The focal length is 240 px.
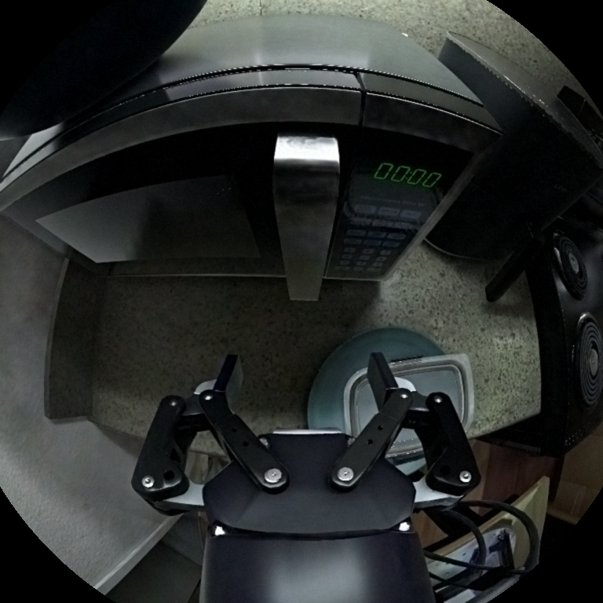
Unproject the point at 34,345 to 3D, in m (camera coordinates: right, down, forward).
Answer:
(-0.389, 0.063, 0.195)

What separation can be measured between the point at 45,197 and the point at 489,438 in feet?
2.923

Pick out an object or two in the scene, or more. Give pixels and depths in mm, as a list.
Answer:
- microwave (344, 104): 90 mm

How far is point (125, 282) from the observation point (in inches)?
14.00

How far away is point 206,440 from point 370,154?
0.373 m

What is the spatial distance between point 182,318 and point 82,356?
20.8cm

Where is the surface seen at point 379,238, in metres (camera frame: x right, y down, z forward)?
(0.070, -0.057, 0.207)

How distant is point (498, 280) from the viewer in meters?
0.279

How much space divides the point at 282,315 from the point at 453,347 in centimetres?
27.0

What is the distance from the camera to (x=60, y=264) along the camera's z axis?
251 millimetres

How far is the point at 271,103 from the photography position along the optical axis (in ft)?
0.298

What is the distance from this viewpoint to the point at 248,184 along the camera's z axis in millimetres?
147

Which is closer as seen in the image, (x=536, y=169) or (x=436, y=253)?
(x=536, y=169)

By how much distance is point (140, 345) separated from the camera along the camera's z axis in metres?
0.326

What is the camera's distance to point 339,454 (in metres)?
0.085

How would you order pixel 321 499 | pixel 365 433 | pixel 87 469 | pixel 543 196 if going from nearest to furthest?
1. pixel 321 499
2. pixel 365 433
3. pixel 543 196
4. pixel 87 469

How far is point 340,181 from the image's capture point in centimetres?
14.3

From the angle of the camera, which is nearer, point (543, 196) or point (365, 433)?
point (365, 433)
